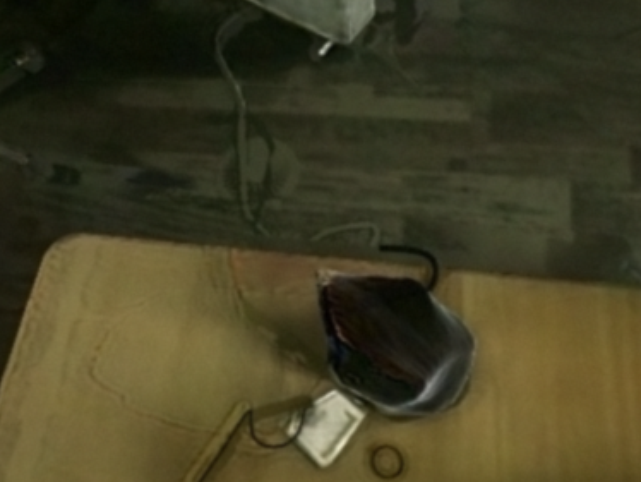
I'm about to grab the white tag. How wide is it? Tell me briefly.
4.9 centimeters, roughly.
